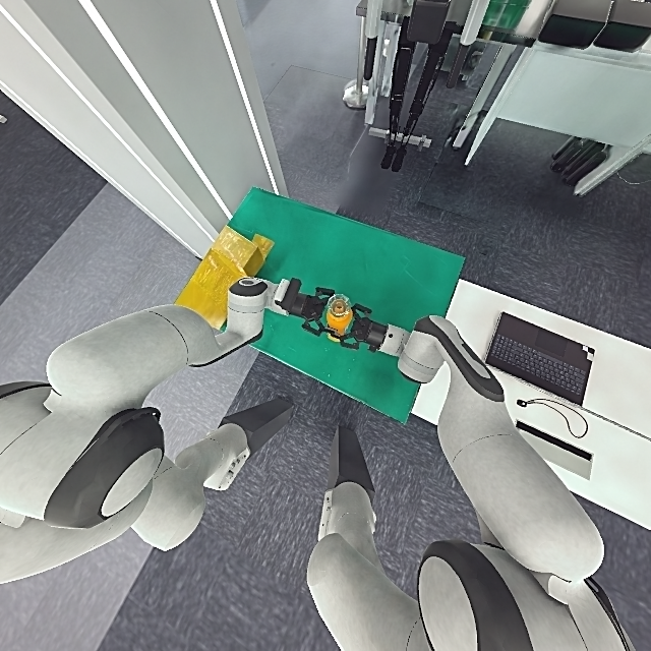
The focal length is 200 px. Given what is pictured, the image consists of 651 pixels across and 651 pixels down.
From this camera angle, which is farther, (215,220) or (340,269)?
(215,220)

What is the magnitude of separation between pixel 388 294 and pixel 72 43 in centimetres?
113.8

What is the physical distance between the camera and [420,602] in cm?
21.5

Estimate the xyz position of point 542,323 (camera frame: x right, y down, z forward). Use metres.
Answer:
(0.924, -0.006, 0.857)

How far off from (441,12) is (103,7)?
1496 mm

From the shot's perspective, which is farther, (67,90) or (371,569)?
(67,90)

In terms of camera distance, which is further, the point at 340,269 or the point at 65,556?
the point at 340,269

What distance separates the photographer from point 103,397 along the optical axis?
0.232m

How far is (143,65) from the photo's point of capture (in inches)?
23.86

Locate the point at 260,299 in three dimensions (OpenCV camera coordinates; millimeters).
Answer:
(-172, -69, 535)

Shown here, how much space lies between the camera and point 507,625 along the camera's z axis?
16.8 cm

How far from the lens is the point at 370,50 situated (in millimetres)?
1230

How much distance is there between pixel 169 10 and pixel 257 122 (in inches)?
18.19

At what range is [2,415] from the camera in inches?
8.35

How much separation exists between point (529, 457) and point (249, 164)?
150.6cm

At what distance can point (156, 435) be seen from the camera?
10.09 inches

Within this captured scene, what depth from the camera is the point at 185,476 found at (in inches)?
18.74
